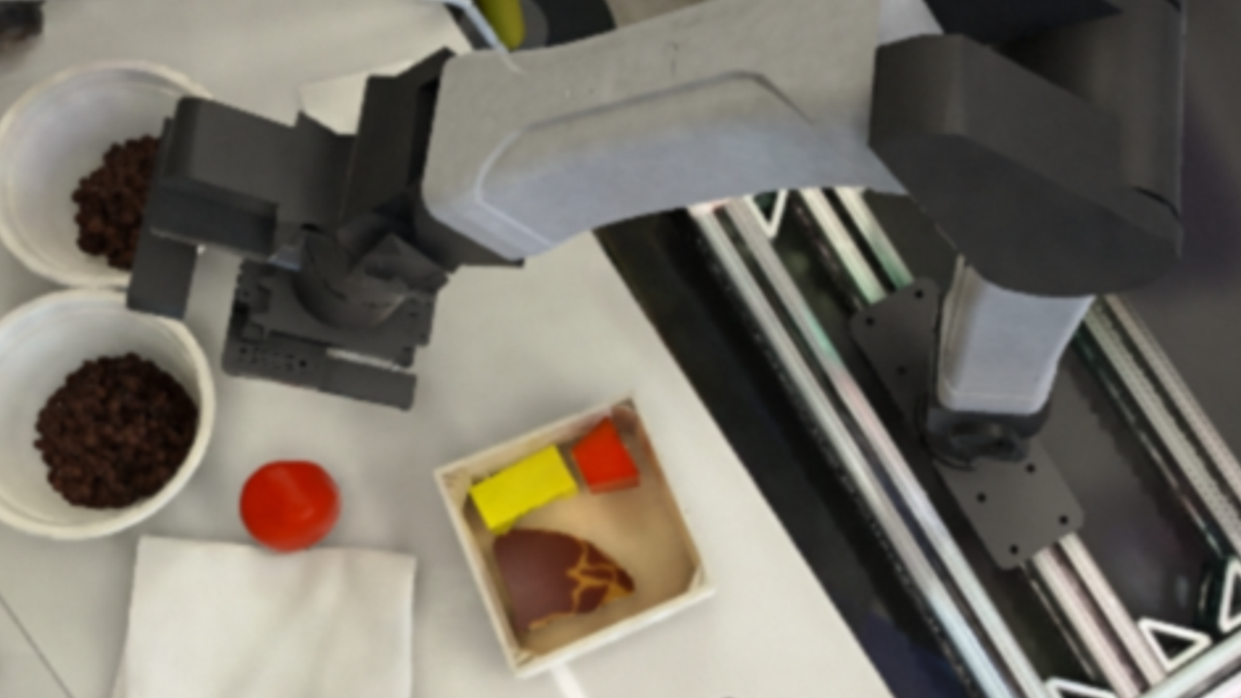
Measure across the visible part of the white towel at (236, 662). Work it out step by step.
Physical size ≈ 16.9 cm
Endpoints: (124, 650), (410, 681)
Size in the image = sqrt((410 - 124)^2 + (681 - 650)^2) = 288 px
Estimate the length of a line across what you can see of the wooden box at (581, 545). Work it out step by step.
Physical size ≈ 13.4 cm
Endpoints: (534, 429), (618, 637)
Size in the image = sqrt((618 - 534)^2 + (637 - 429)^2) = 224 px
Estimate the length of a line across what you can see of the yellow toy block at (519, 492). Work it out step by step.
Physical size ≈ 6.1 cm
Endpoints: (480, 513), (569, 468)
Size in the image = sqrt((569 - 480)^2 + (513 - 468)^2) = 100 px
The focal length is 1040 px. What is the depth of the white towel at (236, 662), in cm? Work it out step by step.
Depth = focal length * physical size / size in the image = 1040 * 16.9 / 288 = 61.0 cm
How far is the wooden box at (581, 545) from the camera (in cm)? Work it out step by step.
Depth = focal length * physical size / size in the image = 1040 * 13.4 / 224 = 62.2 cm
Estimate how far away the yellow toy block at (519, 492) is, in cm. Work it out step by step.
Depth = focal length * physical size / size in the image = 1040 * 6.1 / 100 = 63.4 cm
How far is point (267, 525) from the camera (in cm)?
62.0
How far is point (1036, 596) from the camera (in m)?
0.720
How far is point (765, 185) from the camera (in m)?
0.350
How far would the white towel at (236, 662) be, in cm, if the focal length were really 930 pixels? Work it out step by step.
Depth = focal length * physical size / size in the image = 930 * 16.9 / 288 = 54.6 cm
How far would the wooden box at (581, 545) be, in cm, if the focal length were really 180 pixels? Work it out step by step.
Depth = focal length * physical size / size in the image = 180 * 13.4 / 224 = 10.8 cm
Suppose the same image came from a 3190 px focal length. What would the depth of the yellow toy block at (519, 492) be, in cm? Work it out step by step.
Depth = focal length * physical size / size in the image = 3190 * 6.1 / 100 = 194.6 cm
